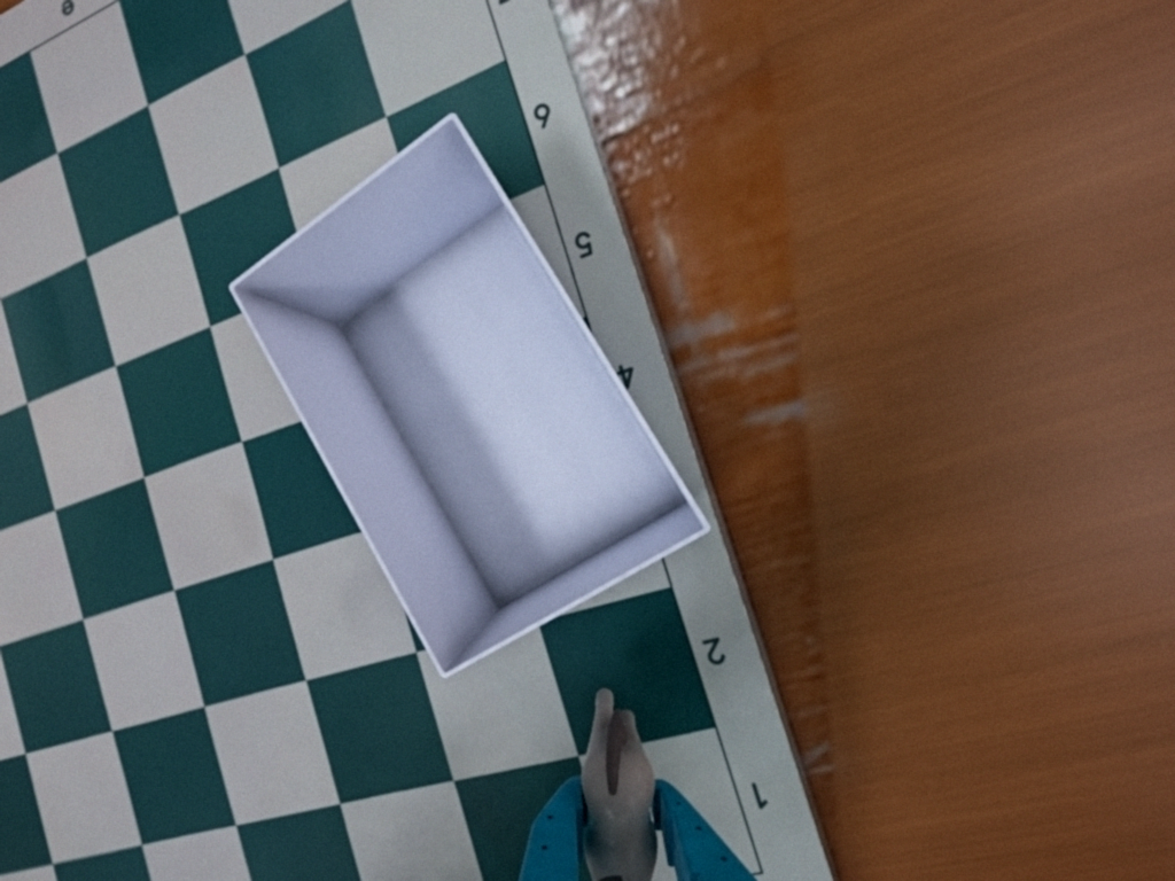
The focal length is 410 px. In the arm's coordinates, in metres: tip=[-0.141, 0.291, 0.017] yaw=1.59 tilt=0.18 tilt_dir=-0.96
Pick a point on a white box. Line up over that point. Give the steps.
White box: at (496, 546)
Going straight down, the gripper lands at: (609, 715)
Offset right in the picture ≈ -0.048 m
Offset up in the picture ≈ 0.068 m
Picture right, in the arm's axes = (cos(yaw), sin(yaw)) = (cos(1.59), sin(1.59)) = (-0.019, 1.000)
Picture up, in the arm's axes = (-sin(yaw), cos(yaw)) = (-1.000, -0.019)
Move = offset right × picture right + offset up × picture up = -0.048 × (-0.019, 1.000) + 0.068 × (-1.000, -0.019) = (-0.067, -0.049) m
New position = tip + move = (-0.141, 0.291) + (-0.067, -0.049) = (-0.208, 0.242) m
Length of the move = √((-0.067)² + (-0.049)²) = 0.083 m
Already lined up (within 0.02 m)? 0.083 ≥ 0.02, so no
